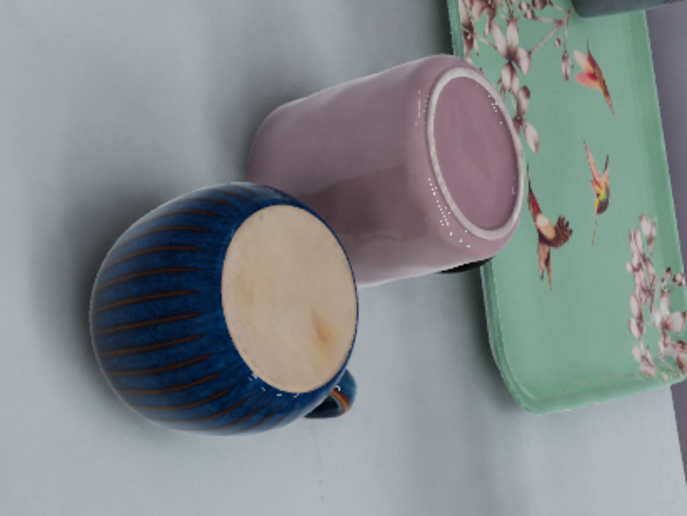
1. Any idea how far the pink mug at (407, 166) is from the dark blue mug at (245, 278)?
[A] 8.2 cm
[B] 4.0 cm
[A]
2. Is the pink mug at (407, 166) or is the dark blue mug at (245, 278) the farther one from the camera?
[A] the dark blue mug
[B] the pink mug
[B]
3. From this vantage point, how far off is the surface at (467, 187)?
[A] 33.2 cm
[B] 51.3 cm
[A]
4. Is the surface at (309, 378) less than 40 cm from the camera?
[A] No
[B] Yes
[B]
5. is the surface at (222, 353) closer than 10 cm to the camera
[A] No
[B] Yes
[A]
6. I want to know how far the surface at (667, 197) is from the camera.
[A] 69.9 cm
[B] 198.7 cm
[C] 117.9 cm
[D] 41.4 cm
[A]
